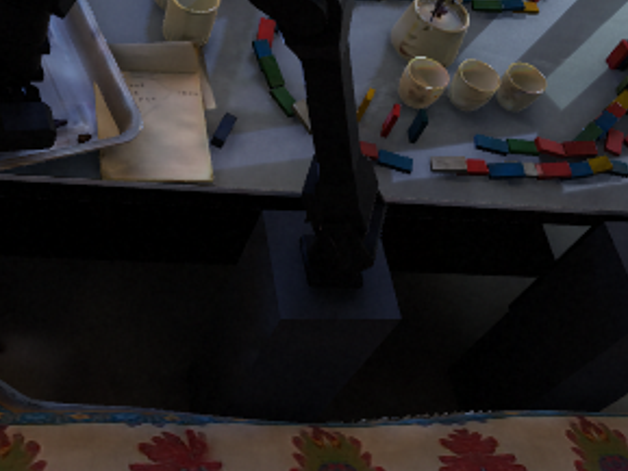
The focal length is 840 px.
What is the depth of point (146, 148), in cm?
97.5
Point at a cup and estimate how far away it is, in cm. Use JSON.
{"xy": [470, 72], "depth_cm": 114.5}
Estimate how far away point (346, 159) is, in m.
0.787
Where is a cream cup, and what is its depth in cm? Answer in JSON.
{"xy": [198, 16], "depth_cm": 104.1}
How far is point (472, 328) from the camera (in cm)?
150.8
